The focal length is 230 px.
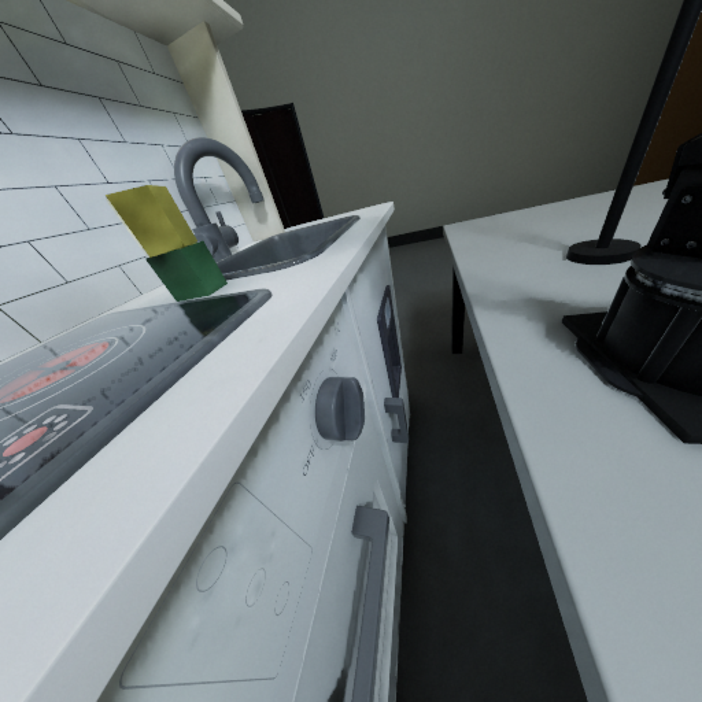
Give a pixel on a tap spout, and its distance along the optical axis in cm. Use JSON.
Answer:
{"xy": [224, 152], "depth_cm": 32.7}

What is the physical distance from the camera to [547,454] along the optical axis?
0.472ft

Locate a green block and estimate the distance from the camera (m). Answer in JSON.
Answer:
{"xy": [192, 266], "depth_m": 0.180}

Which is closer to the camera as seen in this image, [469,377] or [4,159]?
[4,159]

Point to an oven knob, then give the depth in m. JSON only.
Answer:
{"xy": [336, 401], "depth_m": 0.130}

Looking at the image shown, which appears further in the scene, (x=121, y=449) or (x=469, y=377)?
(x=469, y=377)

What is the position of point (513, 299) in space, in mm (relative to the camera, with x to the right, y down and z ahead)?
(204, -64, 288)

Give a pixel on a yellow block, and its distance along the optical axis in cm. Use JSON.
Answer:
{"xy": [144, 225], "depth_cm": 16.3}

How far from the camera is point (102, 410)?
81mm

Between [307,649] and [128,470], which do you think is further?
[307,649]

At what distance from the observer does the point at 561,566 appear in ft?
0.353

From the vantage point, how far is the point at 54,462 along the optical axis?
6.5cm

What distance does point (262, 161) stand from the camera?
4.368 feet

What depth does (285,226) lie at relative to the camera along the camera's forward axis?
5.002 feet

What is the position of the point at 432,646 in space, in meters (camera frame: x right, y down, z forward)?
(0.128, 0.463, 0.361)

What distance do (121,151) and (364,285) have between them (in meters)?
0.321

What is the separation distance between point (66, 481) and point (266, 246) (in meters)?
0.411

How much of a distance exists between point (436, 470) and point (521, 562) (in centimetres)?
19.8

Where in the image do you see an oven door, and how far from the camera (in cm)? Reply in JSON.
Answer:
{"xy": [366, 555], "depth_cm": 25.1}

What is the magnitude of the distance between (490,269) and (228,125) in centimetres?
46.7

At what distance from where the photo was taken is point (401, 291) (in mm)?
1433

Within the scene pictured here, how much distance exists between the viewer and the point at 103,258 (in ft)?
0.808
